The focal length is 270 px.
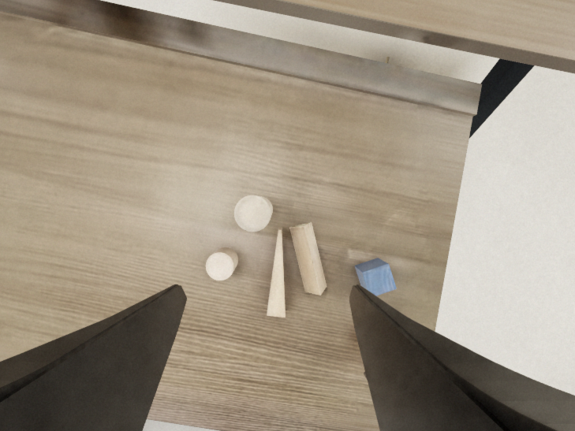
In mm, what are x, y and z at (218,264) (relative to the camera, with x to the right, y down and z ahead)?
(-70, 54, 273)

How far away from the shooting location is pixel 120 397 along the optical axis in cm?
7.5

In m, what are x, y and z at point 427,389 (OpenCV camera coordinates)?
(0.030, 0.039, 0.059)

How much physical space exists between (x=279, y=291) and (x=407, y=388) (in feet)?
0.71

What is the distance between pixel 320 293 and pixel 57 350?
0.25 meters

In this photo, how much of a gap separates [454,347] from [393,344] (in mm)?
17

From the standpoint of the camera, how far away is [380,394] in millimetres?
86

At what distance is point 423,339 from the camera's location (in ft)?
0.21

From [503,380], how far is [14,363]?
0.09 m

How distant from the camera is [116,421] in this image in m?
0.07

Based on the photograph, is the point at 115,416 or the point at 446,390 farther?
the point at 115,416

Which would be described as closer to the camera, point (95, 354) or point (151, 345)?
point (95, 354)

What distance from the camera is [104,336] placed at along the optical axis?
0.07 m

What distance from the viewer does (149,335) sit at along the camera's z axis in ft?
0.29

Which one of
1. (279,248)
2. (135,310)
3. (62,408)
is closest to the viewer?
(62,408)

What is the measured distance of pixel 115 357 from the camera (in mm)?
73

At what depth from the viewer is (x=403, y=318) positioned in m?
0.08
